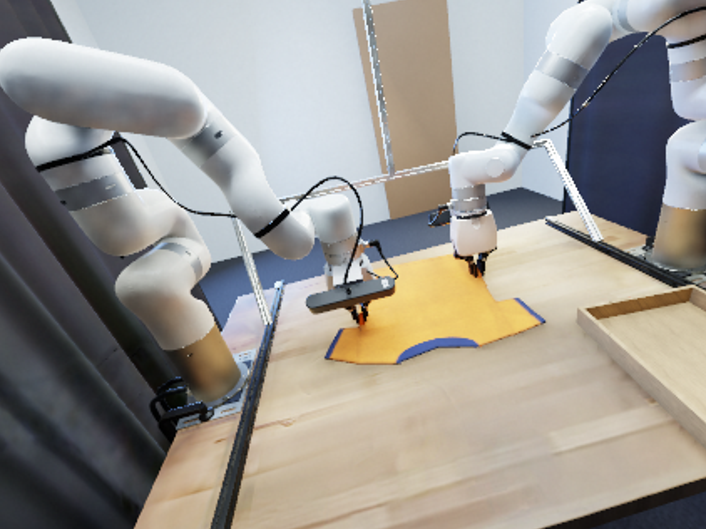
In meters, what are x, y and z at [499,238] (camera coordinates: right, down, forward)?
(0.505, -0.091, 0.983)

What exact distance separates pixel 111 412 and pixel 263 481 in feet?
1.889

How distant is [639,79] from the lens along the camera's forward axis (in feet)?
3.338

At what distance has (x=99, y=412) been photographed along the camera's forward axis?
0.828 meters

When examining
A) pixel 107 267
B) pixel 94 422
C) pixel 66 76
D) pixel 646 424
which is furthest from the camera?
pixel 107 267

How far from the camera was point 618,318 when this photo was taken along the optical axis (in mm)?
571

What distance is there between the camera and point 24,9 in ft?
3.228

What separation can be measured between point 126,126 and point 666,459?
805 millimetres

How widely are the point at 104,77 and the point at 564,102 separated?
72.2cm

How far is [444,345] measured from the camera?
2.074 ft

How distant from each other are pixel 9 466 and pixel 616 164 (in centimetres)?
195.8

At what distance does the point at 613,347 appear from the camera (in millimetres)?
499

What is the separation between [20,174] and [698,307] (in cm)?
148.7

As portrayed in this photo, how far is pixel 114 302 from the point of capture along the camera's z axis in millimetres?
977

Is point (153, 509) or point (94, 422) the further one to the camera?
point (94, 422)

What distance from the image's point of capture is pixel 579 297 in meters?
0.656

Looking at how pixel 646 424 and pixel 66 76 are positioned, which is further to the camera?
pixel 646 424

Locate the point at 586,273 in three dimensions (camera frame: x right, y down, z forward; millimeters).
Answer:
(594, 19, 719)

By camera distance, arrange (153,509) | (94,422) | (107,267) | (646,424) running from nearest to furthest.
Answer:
(646,424) < (153,509) < (94,422) < (107,267)

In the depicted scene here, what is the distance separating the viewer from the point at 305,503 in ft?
1.490

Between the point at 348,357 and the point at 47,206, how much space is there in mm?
831

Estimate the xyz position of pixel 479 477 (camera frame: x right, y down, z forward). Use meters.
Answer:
(0.180, 0.286, 0.415)

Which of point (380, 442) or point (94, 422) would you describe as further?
point (94, 422)
